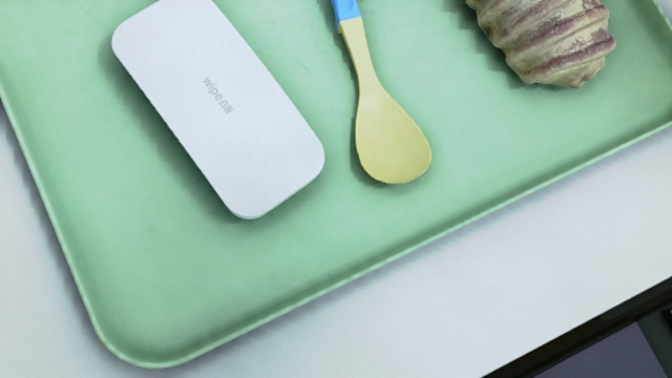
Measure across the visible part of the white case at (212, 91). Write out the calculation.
Real size ≈ 13.0 cm
Endpoints: (150, 5), (289, 196)
Size in the image = √((289 − 150)² + (196 − 5)²) = 236 px
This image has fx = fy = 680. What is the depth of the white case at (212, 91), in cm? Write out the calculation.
Depth = focal length × real size / size in the image = 680 × 13.0 / 236 = 37.5 cm
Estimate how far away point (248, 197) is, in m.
0.35
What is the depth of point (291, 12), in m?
0.40
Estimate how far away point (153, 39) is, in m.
0.36
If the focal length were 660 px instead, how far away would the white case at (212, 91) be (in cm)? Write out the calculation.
Depth = focal length × real size / size in the image = 660 × 13.0 / 236 = 36.4 cm
